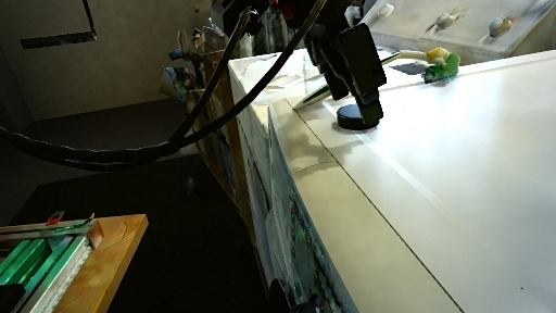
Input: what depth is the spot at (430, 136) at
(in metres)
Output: Around 0.371 m
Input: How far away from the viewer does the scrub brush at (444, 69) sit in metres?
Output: Around 0.515 m
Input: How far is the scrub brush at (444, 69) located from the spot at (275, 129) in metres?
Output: Around 0.274 m
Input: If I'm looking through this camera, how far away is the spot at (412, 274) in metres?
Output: Around 0.209 m
